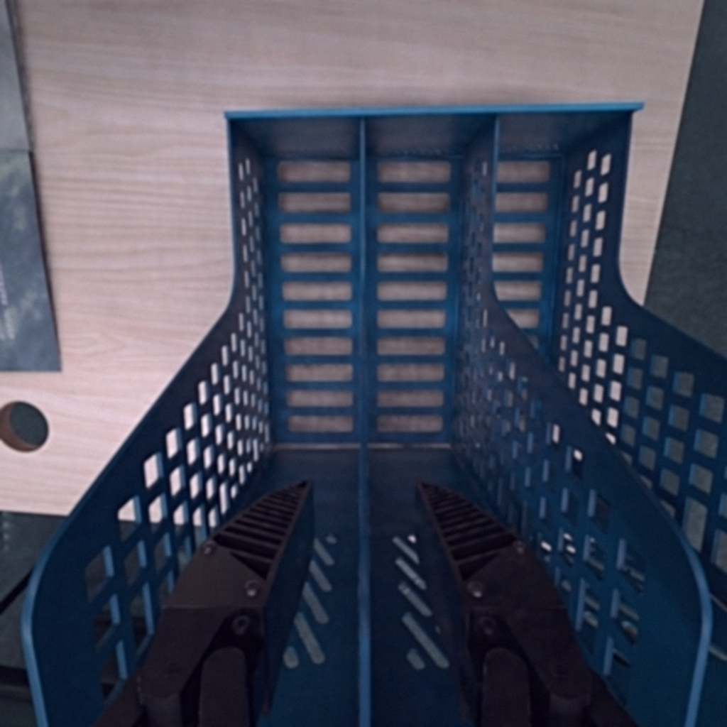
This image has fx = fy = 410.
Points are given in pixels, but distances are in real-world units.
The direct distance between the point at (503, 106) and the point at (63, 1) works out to 0.352 metres.
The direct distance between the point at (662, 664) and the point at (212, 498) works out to 0.197 metres.
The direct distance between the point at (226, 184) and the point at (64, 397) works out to 0.243 metres.
